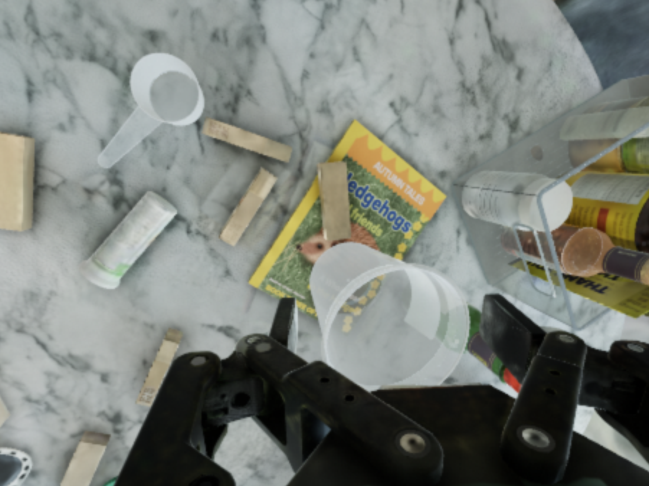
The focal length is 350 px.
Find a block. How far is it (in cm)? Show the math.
Pixel: (5, 150)
Endpoints: (9, 133), (9, 230)
Size in the image = 230 − 133 = 97 px
Real size ≈ 7.6 cm
Depth = focal length × real size / size in the image = 350 × 7.6 / 97 = 27.4 cm
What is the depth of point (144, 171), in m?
0.312
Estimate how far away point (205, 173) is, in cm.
32.4
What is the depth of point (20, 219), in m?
0.285
